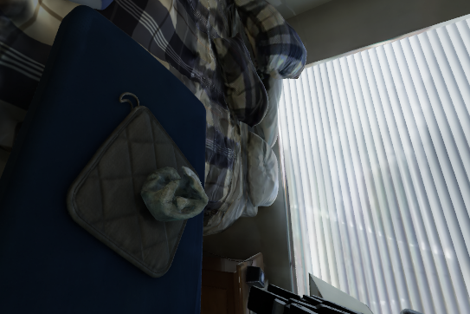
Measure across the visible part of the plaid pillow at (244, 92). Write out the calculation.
Physical span ≈ 48.1 cm
Edge pixels: (226, 38), (255, 125)
Span in the image = √((255 - 226)² + (125 - 38)²) = 92 px
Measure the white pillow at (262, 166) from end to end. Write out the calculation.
Physical span ≈ 36.5 cm
Edge pixels: (262, 138), (262, 205)
Span in the image = 205 - 138 = 67 px
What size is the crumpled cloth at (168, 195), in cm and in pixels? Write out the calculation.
Physical span ≈ 8.2 cm
Edge pixels: (146, 205), (199, 182)
Span in the image = √((199 - 146)² + (205 - 182)²) = 58 px
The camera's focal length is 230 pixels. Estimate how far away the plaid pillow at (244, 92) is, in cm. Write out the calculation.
Distance from the camera = focal length · physical span / span in the image = 230 · 48.1 / 92 = 120.2 cm
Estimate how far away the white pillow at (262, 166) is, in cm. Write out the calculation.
Distance from the camera = focal length · physical span / span in the image = 230 · 36.5 / 67 = 125.3 cm
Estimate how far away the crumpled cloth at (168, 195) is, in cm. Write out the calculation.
Distance from the camera = focal length · physical span / span in the image = 230 · 8.2 / 58 = 32.5 cm
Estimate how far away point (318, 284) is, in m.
1.097
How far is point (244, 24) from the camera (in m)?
1.415
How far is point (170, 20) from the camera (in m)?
0.766
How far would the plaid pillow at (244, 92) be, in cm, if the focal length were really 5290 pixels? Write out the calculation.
Distance from the camera = focal length · physical span / span in the image = 5290 · 48.1 / 92 = 2765.8 cm
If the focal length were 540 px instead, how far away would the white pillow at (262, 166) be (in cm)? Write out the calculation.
Distance from the camera = focal length · physical span / span in the image = 540 · 36.5 / 67 = 294.2 cm
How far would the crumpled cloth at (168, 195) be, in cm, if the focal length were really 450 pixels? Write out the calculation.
Distance from the camera = focal length · physical span / span in the image = 450 · 8.2 / 58 = 63.6 cm
